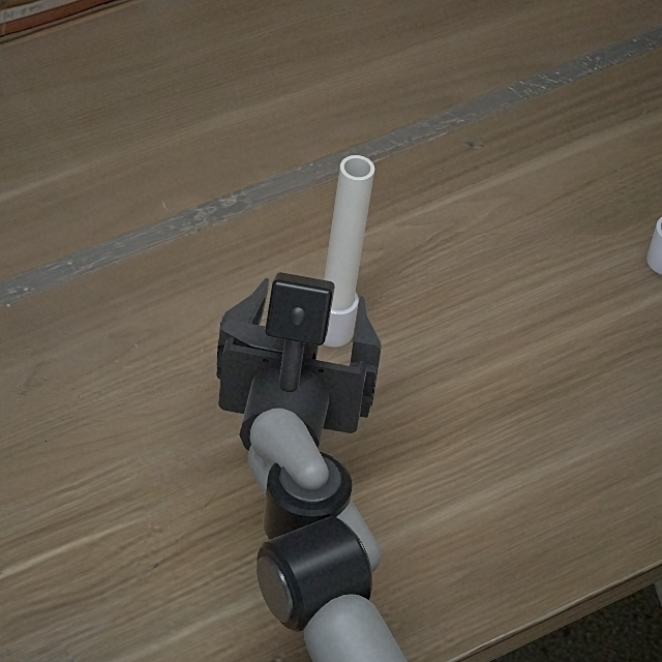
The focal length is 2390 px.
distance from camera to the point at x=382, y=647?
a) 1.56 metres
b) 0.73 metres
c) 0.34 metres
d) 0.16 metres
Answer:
a) 1.56 metres
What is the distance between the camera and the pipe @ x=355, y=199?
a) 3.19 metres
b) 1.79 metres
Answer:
b) 1.79 metres
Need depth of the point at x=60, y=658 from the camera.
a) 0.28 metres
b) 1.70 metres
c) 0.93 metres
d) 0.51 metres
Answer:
b) 1.70 metres
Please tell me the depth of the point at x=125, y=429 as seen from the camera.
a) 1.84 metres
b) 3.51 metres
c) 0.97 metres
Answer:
a) 1.84 metres
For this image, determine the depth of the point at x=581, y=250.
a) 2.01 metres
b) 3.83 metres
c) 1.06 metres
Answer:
a) 2.01 metres
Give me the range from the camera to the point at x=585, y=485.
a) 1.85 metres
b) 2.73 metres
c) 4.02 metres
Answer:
a) 1.85 metres
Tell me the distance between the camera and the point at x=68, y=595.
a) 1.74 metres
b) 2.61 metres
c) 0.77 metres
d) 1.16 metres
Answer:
a) 1.74 metres
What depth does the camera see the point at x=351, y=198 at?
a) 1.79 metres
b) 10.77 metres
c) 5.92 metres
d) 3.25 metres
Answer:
a) 1.79 metres
